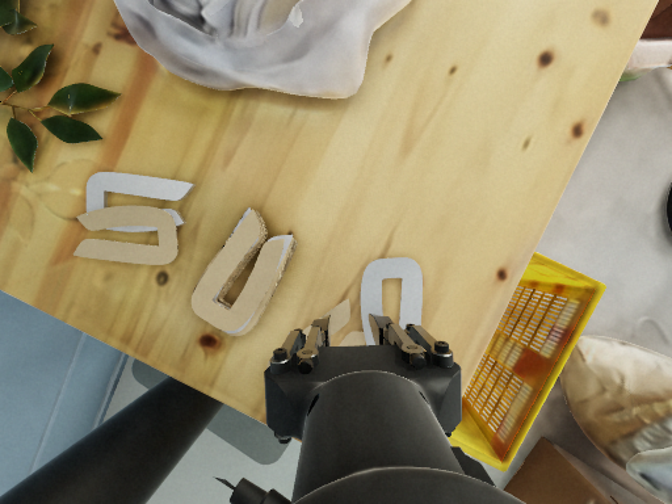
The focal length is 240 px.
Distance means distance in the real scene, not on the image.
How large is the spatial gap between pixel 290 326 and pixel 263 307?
0.126 feet

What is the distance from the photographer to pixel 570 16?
0.24m

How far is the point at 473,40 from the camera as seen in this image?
248 mm

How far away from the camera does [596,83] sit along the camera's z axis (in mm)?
242

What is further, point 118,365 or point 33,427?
point 118,365

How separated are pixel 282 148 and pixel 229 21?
0.11 meters

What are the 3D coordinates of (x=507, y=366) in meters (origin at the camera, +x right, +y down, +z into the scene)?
(0.565, 0.379, 0.787)

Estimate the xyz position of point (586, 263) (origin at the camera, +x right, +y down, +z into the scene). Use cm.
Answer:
(96.4, 4.3, 91.9)

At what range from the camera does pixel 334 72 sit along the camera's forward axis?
218mm

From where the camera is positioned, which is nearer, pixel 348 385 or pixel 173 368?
pixel 348 385

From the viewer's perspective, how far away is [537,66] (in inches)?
9.65

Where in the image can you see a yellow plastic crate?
(541, 368)

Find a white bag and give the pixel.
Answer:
[337,57]

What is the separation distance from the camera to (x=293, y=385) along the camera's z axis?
0.10 metres

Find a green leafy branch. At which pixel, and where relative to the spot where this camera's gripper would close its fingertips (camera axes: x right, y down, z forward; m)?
[33, 67], offset (-0.357, -0.272, 0.042)

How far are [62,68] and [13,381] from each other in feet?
2.88

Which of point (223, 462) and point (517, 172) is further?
point (223, 462)

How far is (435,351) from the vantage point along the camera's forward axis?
0.11 m

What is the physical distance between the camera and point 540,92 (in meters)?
0.24

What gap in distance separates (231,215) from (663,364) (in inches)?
50.27
